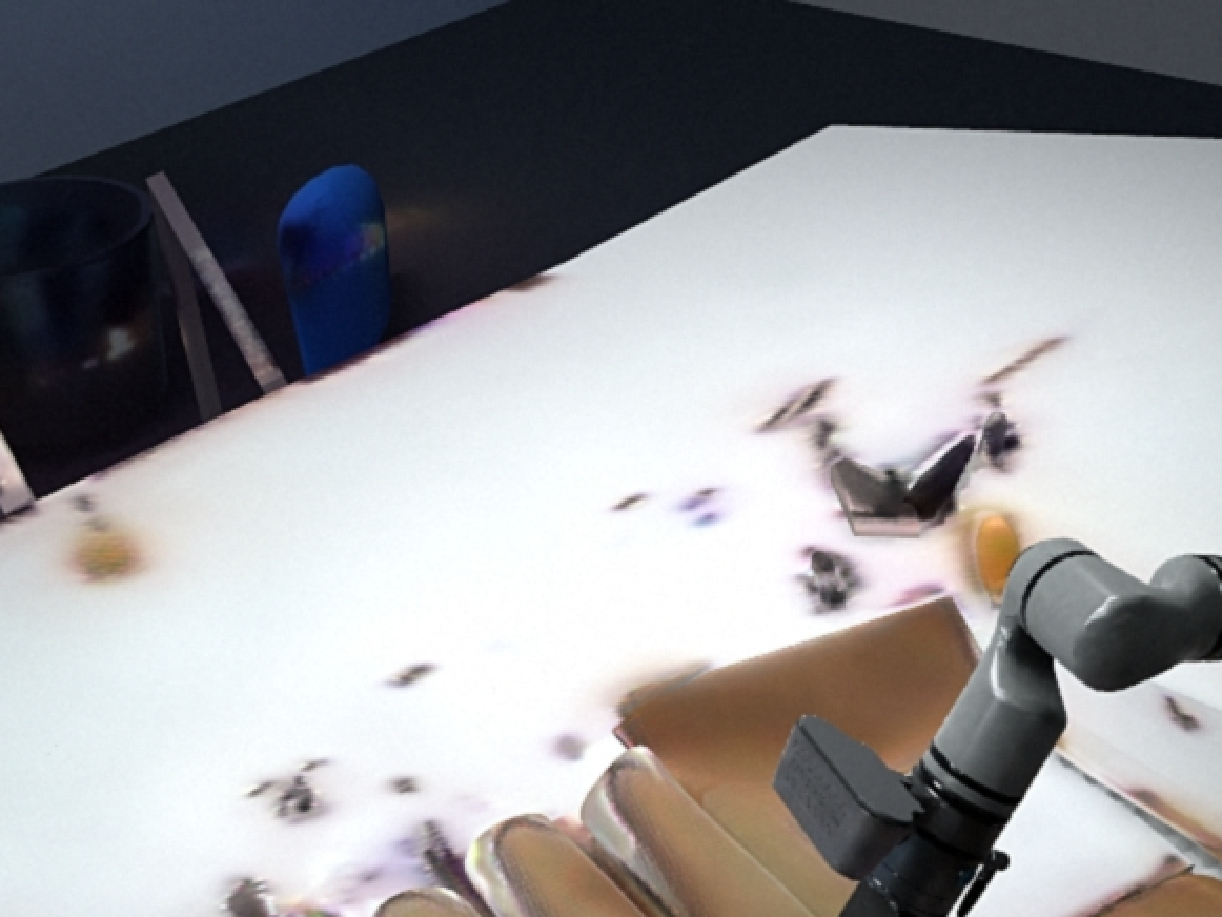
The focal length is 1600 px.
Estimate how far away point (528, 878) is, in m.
1.20
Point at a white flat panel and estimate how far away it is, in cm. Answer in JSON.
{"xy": [1208, 754], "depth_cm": 135.8}
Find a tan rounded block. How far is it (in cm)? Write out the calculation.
Location: (701, 875)
Endpoints: (656, 907), (732, 839)
Size in the image = sqrt((732 - 656)^2 + (907 - 839)^2) = 102 px
True size ≈ 7.6 cm
Distance from the camera = focal length * true size / size in the image = 1600 * 7.6 / 102 = 119.2 cm
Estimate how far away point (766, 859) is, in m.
1.25
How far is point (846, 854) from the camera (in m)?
0.79
